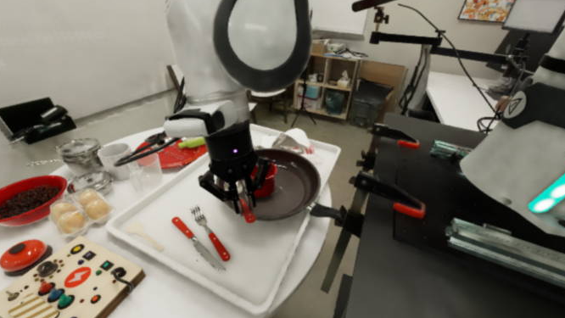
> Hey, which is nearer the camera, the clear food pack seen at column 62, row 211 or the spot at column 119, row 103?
Pretty sure it's the clear food pack seen at column 62, row 211.
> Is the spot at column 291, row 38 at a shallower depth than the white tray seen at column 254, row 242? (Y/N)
Y
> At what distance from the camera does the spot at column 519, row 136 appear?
24.7cm, roughly.
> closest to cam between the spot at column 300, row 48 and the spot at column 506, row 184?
The spot at column 300, row 48, by the look of it.
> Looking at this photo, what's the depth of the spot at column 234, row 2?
The camera is 18.6cm from the spot at column 234, row 2.
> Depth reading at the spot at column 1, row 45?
103.6cm.
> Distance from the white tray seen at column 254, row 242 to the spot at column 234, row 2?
Straight line: 49.6cm.
